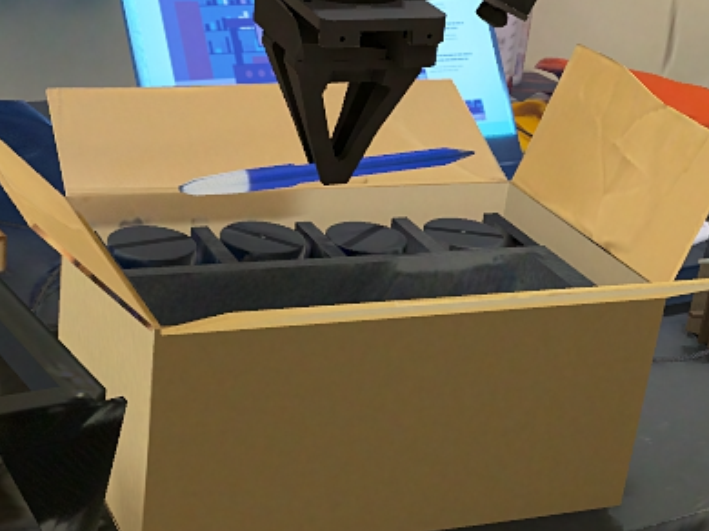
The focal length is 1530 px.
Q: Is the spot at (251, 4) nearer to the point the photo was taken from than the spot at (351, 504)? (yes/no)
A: no
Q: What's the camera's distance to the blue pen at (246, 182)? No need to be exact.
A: roughly 31 in
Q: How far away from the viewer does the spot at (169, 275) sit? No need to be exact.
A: roughly 32 in
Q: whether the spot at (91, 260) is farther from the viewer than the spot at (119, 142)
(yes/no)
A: no
